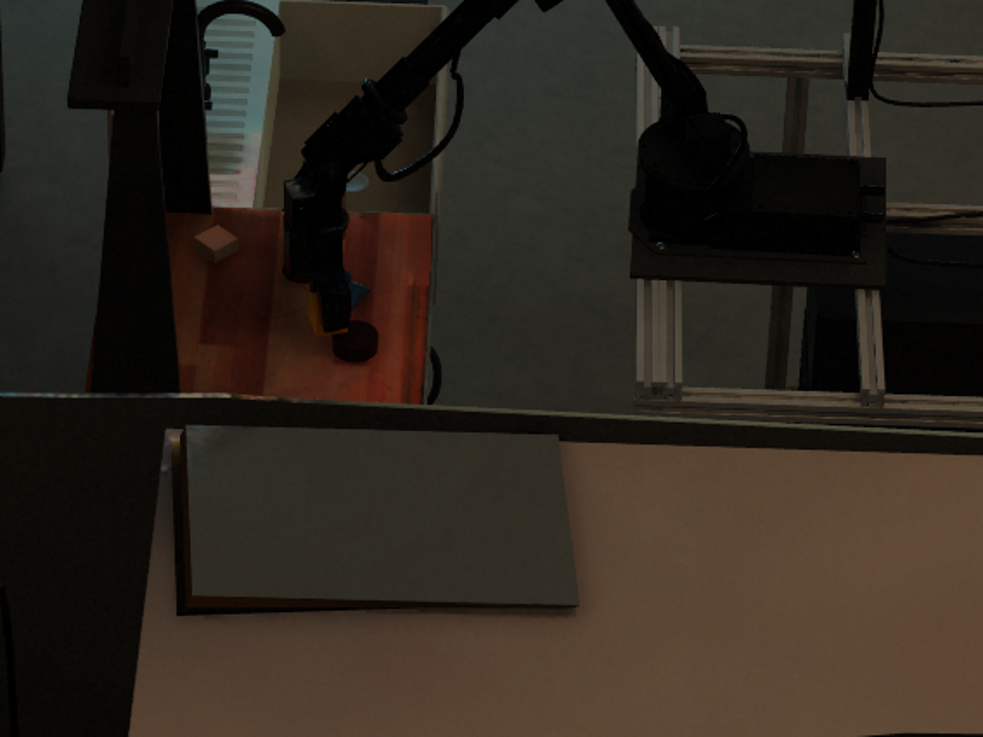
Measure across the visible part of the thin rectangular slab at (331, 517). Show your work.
Real span ≈ 31.1 cm
Edges: (173, 521), (567, 513)
Span in the image = √((567 − 173)² + (521 − 513)²) = 394 px
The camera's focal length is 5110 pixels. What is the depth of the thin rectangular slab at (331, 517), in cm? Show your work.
Distance = focal length × real span ÷ span in the image = 5110 × 31.1 ÷ 394 = 403.4 cm
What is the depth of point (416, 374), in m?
4.478
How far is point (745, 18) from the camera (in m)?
5.908
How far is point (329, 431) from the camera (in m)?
4.126
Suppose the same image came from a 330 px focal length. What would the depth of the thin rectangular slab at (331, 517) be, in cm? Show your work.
Distance = focal length × real span ÷ span in the image = 330 × 31.1 ÷ 394 = 26.0 cm
